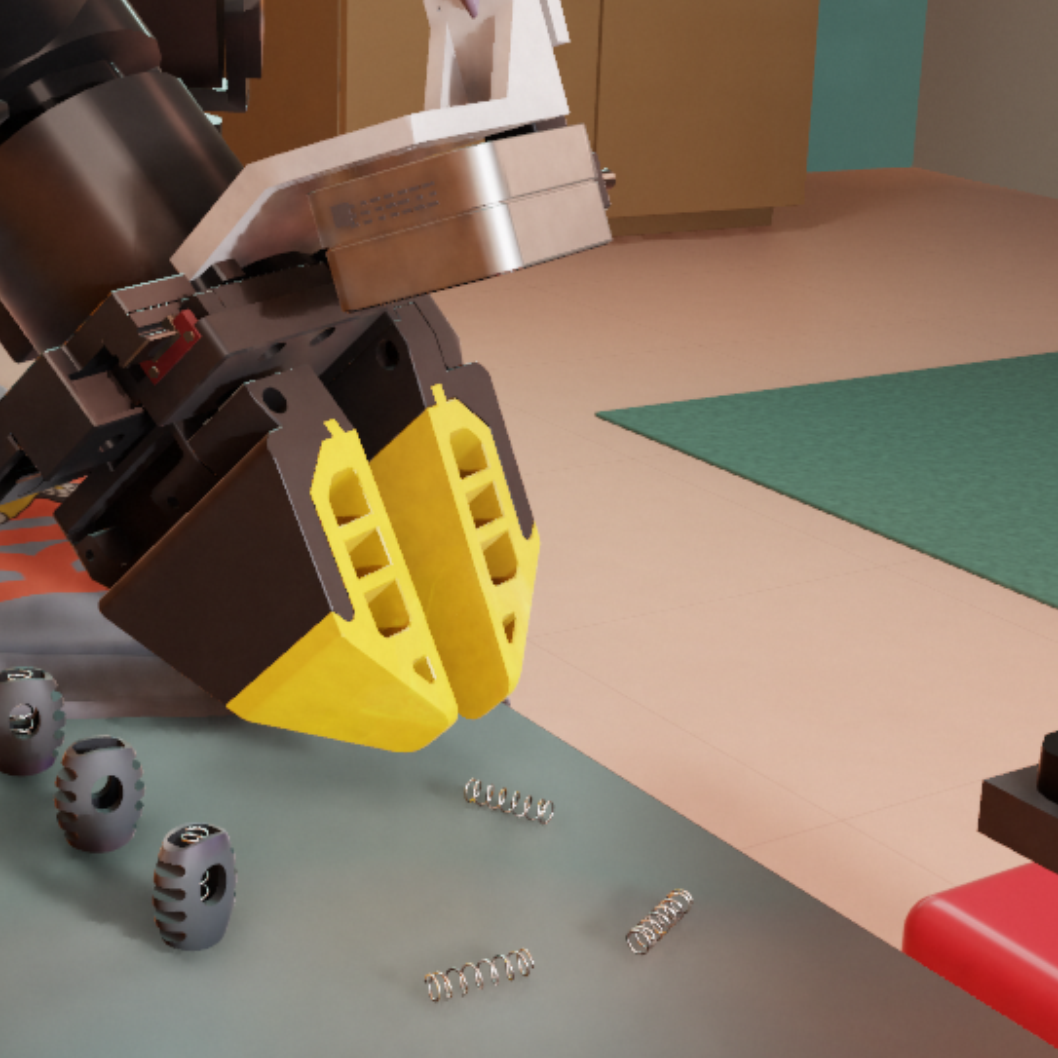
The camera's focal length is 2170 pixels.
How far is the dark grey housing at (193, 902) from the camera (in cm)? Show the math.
Real size ≈ 2.2 cm
Edges: (189, 950), (200, 822)
Size in pixels = √((200 − 189)² + (950 − 822)²) = 128 px
Depth = focal length × real size / size in pixels = 2170 × 2.2 / 128 = 37.3 cm
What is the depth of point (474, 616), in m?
0.45
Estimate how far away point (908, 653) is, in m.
1.83
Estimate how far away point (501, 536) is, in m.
0.46
